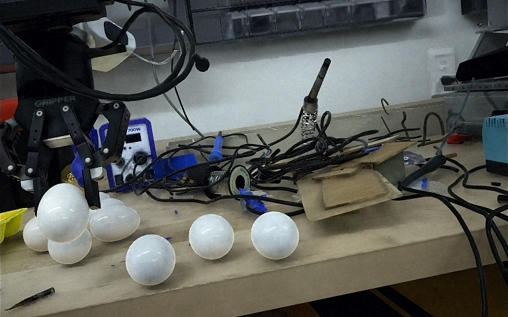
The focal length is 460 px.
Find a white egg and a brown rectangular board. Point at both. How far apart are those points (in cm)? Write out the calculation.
White egg: at (62, 217), depth: about 40.8 cm
Brown rectangular board: at (352, 186), depth: about 55.1 cm
Difference in the image plane: about 28.6 cm
Depth difference = 55.1 - 40.8 = 14.3 cm
Total distance = sqrt(difference in the image plane^2 + depth difference^2) = sqrt(28.6^2 + 14.3^2) = 32.0 cm
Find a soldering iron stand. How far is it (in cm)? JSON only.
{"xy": [311, 106], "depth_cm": 88.2}
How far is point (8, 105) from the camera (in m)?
0.866
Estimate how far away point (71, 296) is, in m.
0.432
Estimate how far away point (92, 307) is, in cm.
40.6
